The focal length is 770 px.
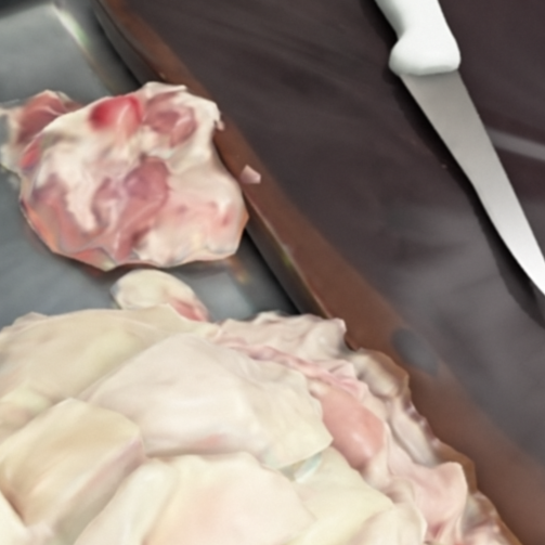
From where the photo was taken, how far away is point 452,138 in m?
0.37

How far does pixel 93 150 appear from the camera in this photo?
36.7cm

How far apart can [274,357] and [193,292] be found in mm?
105

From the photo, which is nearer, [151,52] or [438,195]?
[438,195]

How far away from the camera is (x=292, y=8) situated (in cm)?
41.9

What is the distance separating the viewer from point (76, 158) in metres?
0.37

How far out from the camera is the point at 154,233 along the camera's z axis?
365mm

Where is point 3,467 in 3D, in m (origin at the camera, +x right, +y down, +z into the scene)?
(-0.068, 0.050, 0.198)

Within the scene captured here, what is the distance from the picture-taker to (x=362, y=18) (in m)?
0.42

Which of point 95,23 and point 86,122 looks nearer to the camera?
point 86,122

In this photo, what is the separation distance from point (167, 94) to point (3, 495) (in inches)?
9.32

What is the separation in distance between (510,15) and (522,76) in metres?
0.04

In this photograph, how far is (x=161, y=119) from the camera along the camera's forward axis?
0.37 meters

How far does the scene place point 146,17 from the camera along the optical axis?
413 millimetres

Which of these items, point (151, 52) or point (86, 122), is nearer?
point (86, 122)

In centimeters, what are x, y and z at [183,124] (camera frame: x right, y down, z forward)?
(-4.1, -6.8, 36.8)

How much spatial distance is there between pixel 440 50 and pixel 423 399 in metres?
0.18
